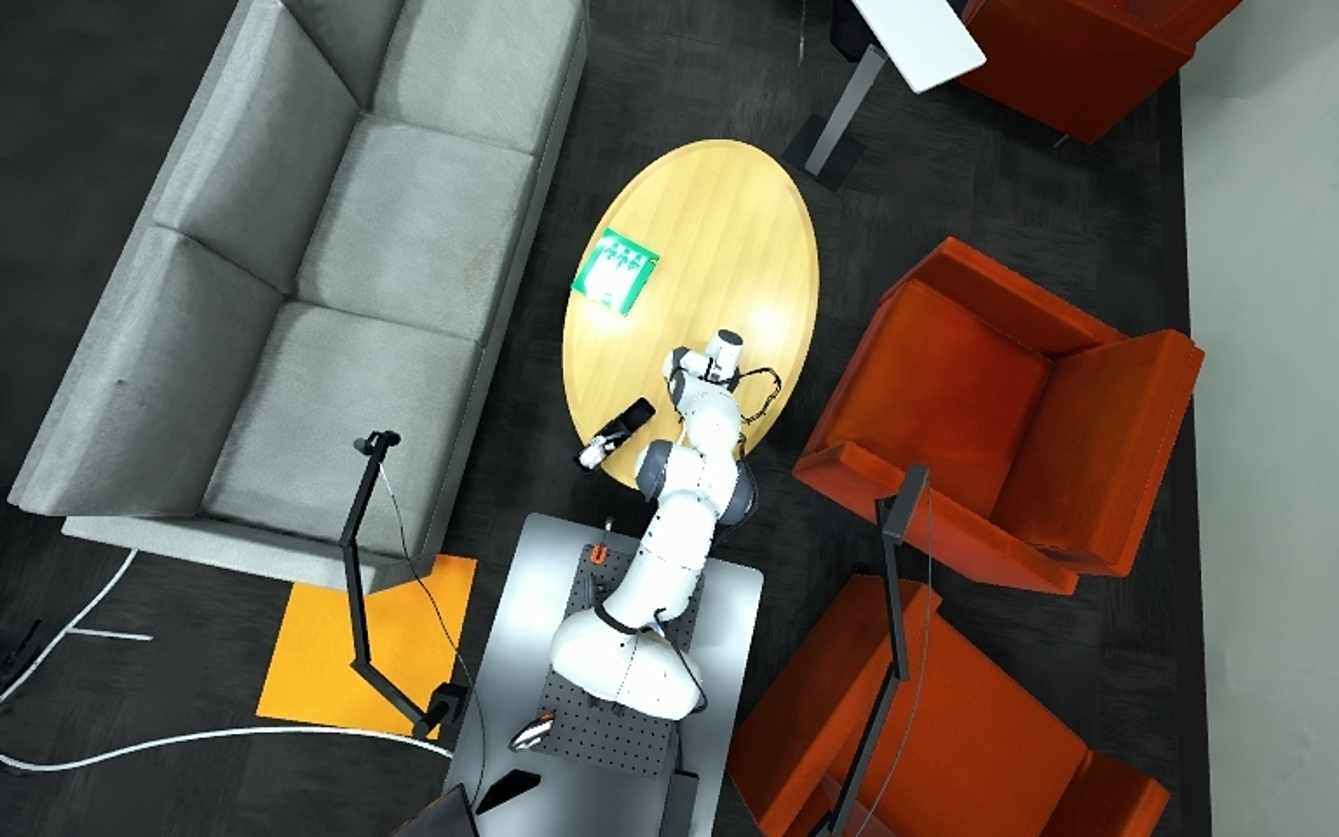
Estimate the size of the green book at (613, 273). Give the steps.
Physical size ~ 22.9 cm
Opposite edges: (597, 303), (632, 242)
Size in pixels = sqrt((632 - 597)**2 + (303 - 242)**2) = 70 px
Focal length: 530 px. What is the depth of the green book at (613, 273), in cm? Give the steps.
Depth = focal length * physical size / size in pixels = 530 * 22.9 / 70 = 173.4 cm
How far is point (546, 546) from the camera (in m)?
1.261
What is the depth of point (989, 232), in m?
2.412
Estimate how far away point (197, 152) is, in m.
1.317
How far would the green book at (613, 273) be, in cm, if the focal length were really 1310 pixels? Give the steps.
Depth = focal length * physical size / size in pixels = 1310 * 22.9 / 70 = 428.6 cm
